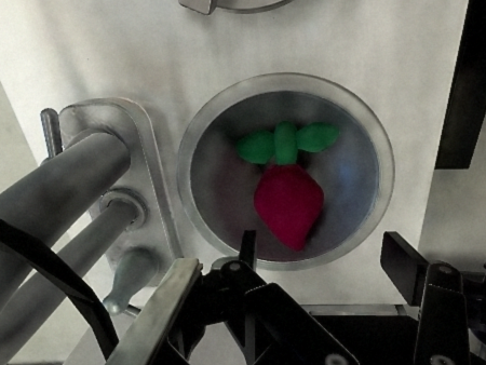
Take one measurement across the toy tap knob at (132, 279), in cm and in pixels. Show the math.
Actual size ~ 5.0 cm
Edges: (117, 315), (145, 250)
Size in the image = sqrt((145 - 117)**2 + (315 - 250)**2) = 71 px
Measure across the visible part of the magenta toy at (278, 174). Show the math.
Actual size ~ 9.1 cm
Edges: (267, 226), (291, 123)
Size in the image = sqrt((291 - 267)**2 + (226 - 123)**2) = 106 px
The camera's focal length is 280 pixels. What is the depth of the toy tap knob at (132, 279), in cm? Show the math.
Distance from the camera = focal length * actual size / size in the image = 280 * 5.0 / 71 = 19.7 cm
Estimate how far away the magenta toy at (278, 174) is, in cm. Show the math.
Distance from the camera = focal length * actual size / size in the image = 280 * 9.1 / 106 = 24.0 cm
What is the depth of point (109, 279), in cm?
27.0
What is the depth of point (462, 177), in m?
0.659
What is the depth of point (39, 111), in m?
0.202
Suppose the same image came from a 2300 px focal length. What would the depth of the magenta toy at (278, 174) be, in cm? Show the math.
Distance from the camera = focal length * actual size / size in the image = 2300 * 9.1 / 106 = 197.5 cm
